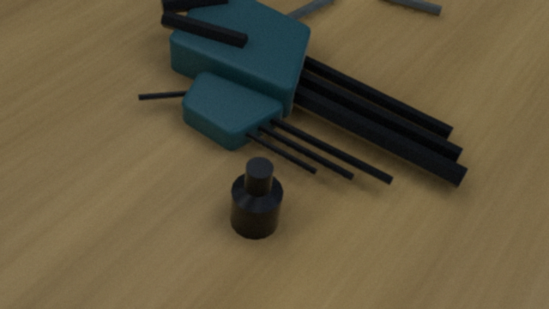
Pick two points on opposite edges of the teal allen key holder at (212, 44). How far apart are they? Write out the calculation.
Physical span ≈ 14.3 cm
Edges: (169, 39), (461, 182)
Apparent span = √((461 − 169)² + (182 − 39)²) = 325 px
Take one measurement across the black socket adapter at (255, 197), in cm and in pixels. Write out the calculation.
Physical span ≈ 1.9 cm
Edges: (230, 194), (282, 202)
Apparent span = √((282 − 230)² + (202 − 194)²) = 53 px
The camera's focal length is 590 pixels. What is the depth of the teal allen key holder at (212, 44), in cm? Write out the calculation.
Distance = focal length × physical span ÷ apparent span = 590 × 14.3 ÷ 325 = 26.0 cm
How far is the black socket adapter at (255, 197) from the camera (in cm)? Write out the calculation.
Distance = focal length × physical span ÷ apparent span = 590 × 1.9 ÷ 53 = 21.2 cm
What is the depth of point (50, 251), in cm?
21.5
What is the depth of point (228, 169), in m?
0.247
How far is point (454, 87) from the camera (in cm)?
29.4
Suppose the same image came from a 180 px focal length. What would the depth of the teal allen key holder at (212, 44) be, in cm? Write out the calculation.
Distance = focal length × physical span ÷ apparent span = 180 × 14.3 ÷ 325 = 7.9 cm
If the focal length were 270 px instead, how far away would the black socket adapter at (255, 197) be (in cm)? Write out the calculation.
Distance = focal length × physical span ÷ apparent span = 270 × 1.9 ÷ 53 = 9.7 cm
